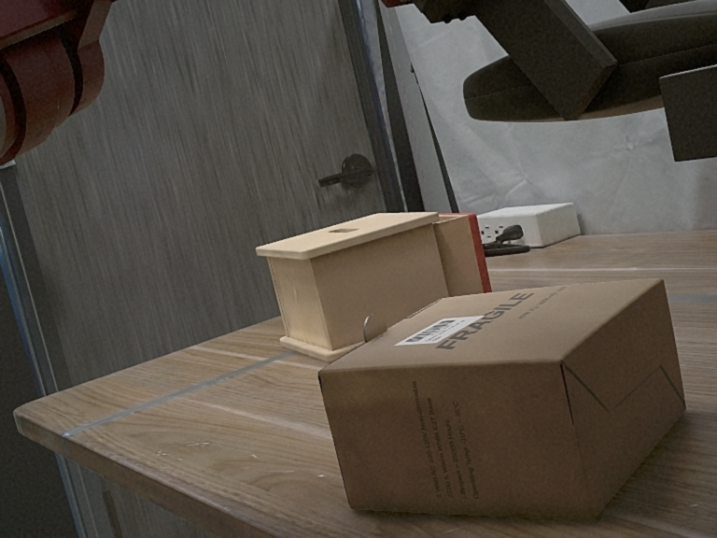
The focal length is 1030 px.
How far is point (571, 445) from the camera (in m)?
0.502
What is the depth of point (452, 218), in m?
1.065
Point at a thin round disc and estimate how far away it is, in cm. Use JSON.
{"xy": [379, 326], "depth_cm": 63.3}
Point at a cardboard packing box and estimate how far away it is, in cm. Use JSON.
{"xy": [548, 403], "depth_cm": 50.4}
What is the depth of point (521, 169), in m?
1.453
